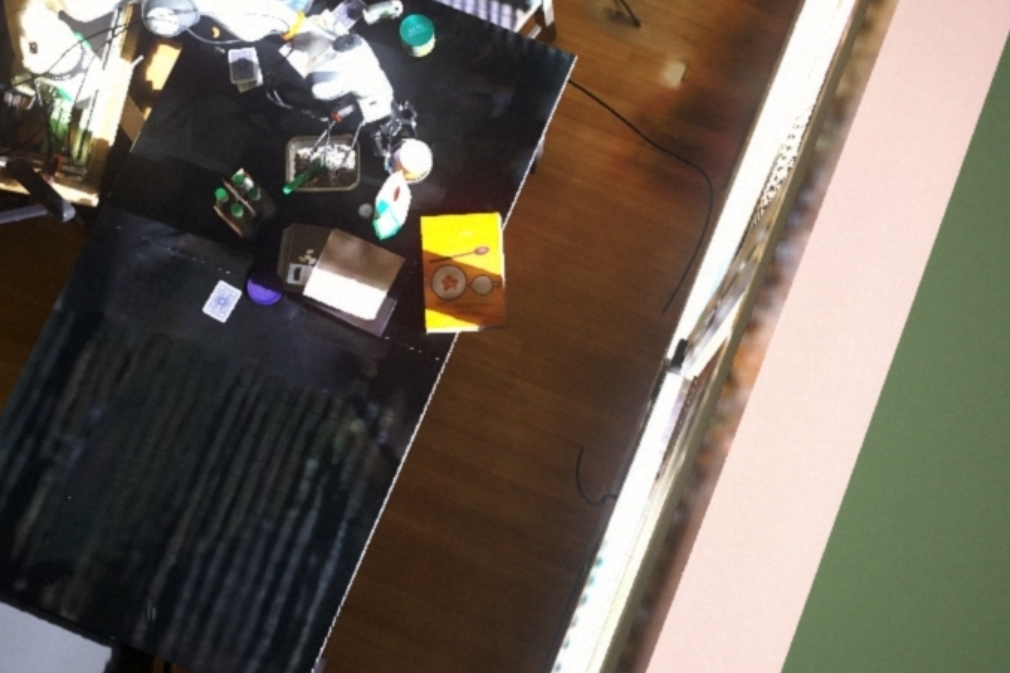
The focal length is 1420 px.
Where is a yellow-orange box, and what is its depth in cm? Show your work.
Location: (466, 293)
Edge pixels: (460, 214), (466, 331)
Size in pixels = sqrt((466 - 460)^2 + (331 - 214)^2) = 117 px
True size: about 29.3 cm
Depth = focal length * true size / size in pixels = 1420 * 29.3 / 117 = 355.6 cm
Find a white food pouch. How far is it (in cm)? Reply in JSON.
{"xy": [390, 214], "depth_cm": 347.3}
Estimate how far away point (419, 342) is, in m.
3.52
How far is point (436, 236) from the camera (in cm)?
352.4
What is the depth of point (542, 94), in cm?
365.7
